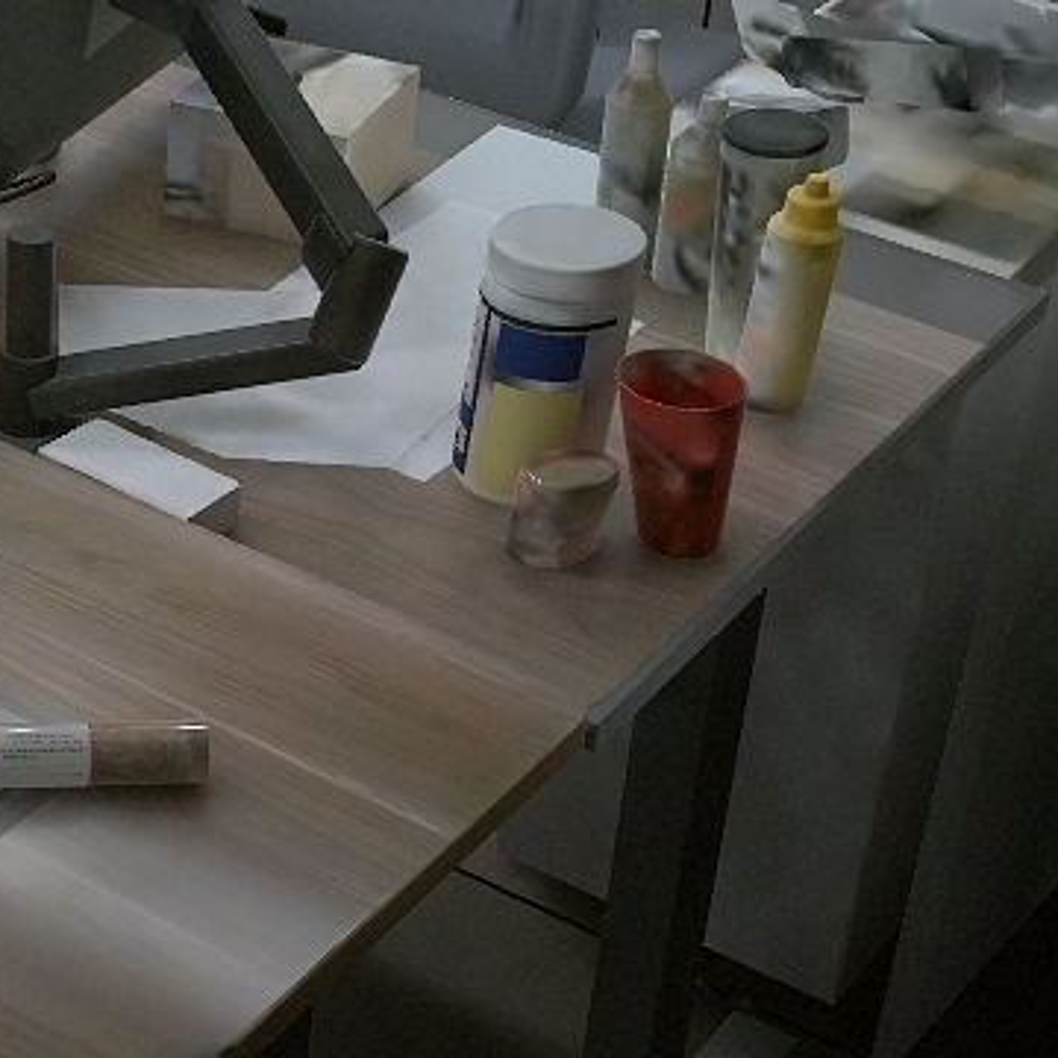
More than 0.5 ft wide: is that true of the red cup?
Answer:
no
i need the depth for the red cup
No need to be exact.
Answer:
7 ft
